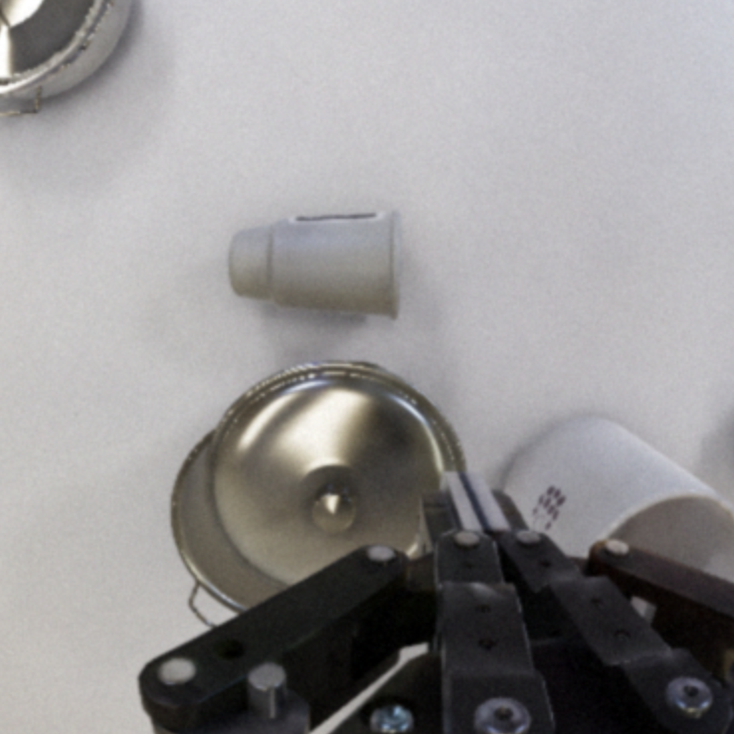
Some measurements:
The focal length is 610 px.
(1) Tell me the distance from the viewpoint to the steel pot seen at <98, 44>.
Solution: 22.4 cm
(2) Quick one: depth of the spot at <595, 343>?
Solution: 28.3 cm
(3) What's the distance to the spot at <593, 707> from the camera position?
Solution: 7.4 cm
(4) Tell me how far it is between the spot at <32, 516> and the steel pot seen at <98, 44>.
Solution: 24.3 cm
